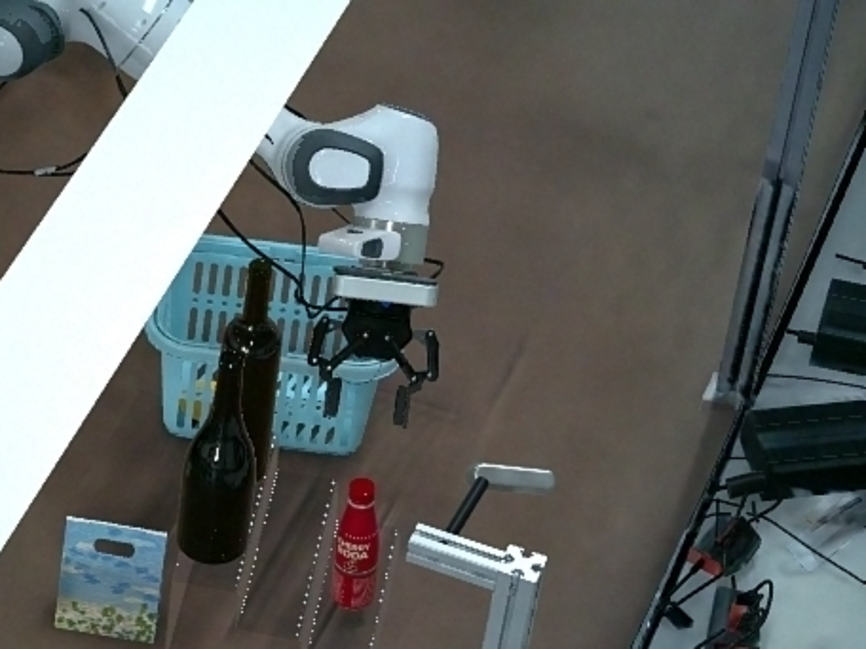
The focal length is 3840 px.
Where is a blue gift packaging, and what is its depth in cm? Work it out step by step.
Location: (128, 602)
Opposite edges: (61, 571), (160, 588)
Size in the image = √((160 − 61)² + (588 − 571)²) = 100 px
Actual size ≈ 12.1 cm
Depth = focal length × actual size ÷ size in the image = 3840 × 12.1 ÷ 100 = 464.6 cm
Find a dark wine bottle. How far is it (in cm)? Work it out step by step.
Location: (221, 482)
Opposite edges: (186, 453), (256, 460)
Size in the image = √((256 − 186)² + (460 − 453)²) = 70 px
Actual size ≈ 8.1 cm
Depth = focal length × actual size ÷ size in the image = 3840 × 8.1 ÷ 70 = 444.3 cm
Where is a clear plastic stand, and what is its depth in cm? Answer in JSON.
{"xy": [293, 517], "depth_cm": 468.6}
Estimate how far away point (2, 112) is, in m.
5.367
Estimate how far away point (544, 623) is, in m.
4.722
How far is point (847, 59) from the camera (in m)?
5.655
